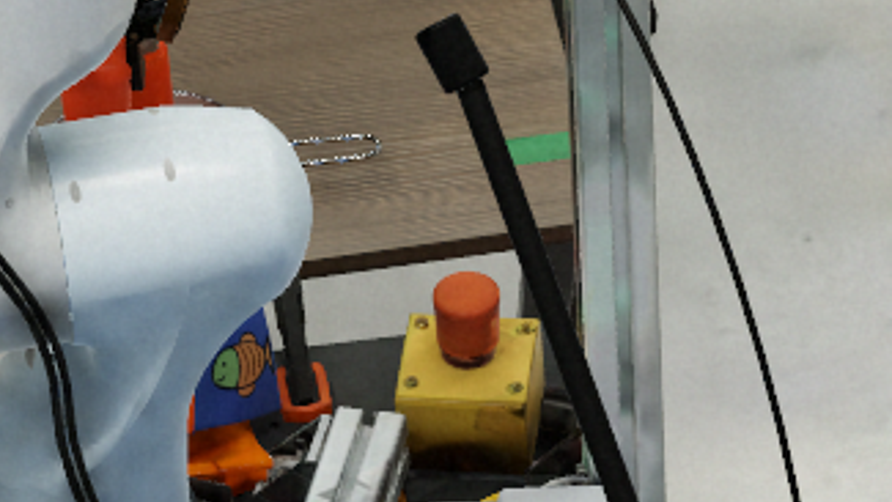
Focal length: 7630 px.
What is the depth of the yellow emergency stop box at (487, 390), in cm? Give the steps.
Actual span ~ 11.3 cm
Opposite edges: (487, 275), (487, 473)
Apparent span = 473 - 275 = 198 px
Depth = focal length * actual span / apparent span = 7630 * 11.3 / 198 = 435.4 cm
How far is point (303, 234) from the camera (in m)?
3.756
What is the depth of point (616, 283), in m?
4.035
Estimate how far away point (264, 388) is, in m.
4.195
